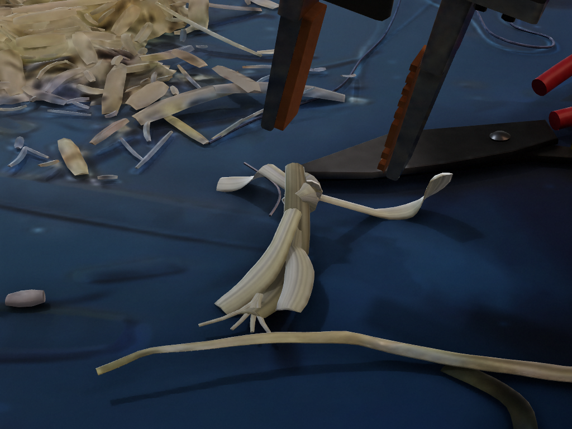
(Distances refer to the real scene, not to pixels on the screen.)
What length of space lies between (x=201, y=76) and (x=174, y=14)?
0.045 meters

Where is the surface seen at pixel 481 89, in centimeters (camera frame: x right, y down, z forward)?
(8.3, -5.3, 54.2)

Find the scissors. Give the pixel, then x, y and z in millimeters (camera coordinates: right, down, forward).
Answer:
[538,142], at (94, -27, 477)

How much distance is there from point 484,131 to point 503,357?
0.140m

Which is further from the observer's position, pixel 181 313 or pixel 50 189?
pixel 50 189

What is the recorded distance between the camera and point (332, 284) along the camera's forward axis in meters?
0.408

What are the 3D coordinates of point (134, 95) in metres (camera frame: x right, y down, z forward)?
(-0.064, -0.050, 0.541)

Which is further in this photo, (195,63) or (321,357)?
(195,63)

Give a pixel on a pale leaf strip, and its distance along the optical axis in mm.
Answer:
[489,365], 359 mm

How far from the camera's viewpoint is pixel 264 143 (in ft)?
1.649

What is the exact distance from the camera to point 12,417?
35.2 centimetres

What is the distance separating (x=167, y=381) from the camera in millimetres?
365

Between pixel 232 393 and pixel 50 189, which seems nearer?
pixel 232 393

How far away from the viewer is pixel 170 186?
47.3 centimetres

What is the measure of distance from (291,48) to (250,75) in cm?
19.2

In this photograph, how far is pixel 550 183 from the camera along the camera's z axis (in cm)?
46.4

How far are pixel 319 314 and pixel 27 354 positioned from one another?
0.089 m

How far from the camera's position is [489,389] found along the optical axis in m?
0.352

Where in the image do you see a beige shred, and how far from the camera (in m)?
(110,105), 0.535 m

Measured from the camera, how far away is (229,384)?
14.25 inches
